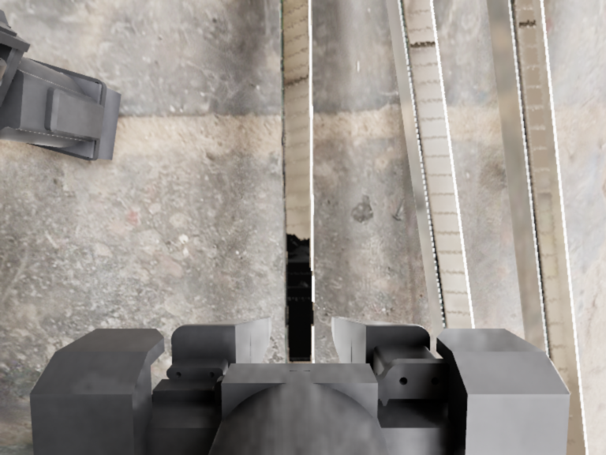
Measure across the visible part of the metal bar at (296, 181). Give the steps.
Real span: about 2.1 cm
Opposite edges: (281, 181), (313, 181)
Span in the image = 313 - 281 = 32 px
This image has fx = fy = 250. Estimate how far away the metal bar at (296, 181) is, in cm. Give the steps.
Distance = focal length * real span / span in the image = 250 * 2.1 / 32 = 16.4 cm
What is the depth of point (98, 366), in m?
0.087
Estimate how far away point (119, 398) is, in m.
0.082
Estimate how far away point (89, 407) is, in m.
0.082
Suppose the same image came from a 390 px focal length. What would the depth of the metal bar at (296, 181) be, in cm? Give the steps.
Distance = focal length * real span / span in the image = 390 * 2.1 / 32 = 25.6 cm
